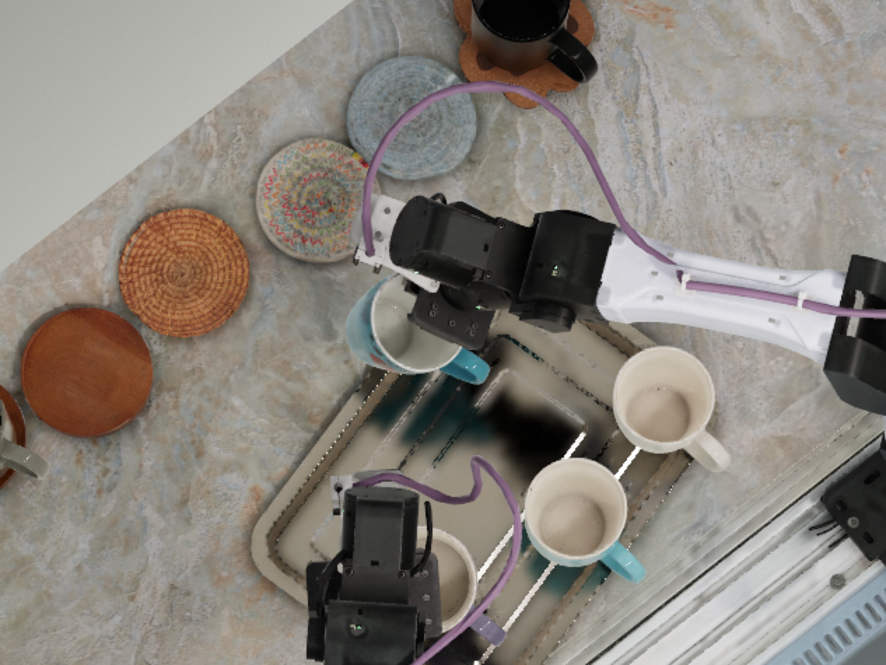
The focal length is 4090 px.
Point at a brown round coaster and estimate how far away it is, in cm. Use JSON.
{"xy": [95, 387], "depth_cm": 339.6}
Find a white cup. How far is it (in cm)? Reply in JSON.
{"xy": [679, 415], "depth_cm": 340.5}
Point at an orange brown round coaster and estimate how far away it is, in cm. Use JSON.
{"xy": [210, 282], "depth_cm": 342.2}
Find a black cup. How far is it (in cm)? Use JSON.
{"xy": [493, 32], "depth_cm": 336.4}
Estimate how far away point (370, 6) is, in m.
3.474
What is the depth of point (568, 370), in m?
3.418
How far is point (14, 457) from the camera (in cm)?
327.9
